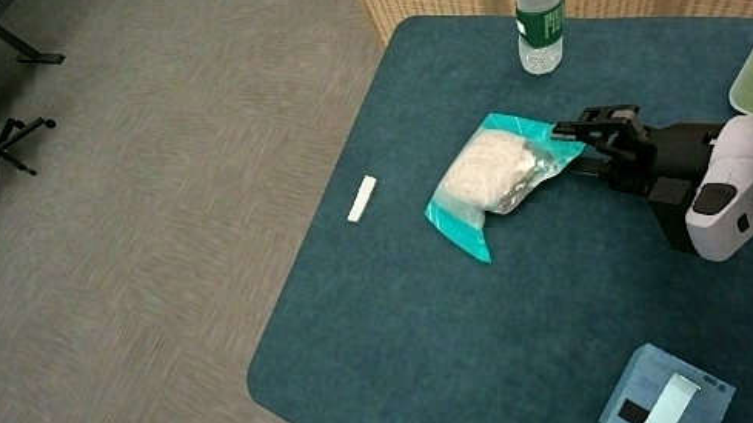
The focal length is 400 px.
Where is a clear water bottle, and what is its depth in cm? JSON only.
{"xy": [535, 22], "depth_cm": 53.9}
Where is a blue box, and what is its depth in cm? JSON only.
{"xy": [636, 389], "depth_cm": 36.6}
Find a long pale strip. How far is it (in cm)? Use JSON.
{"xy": [678, 402], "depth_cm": 35.2}
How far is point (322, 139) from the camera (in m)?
1.753
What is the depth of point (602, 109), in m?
0.423
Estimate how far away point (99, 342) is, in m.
1.710
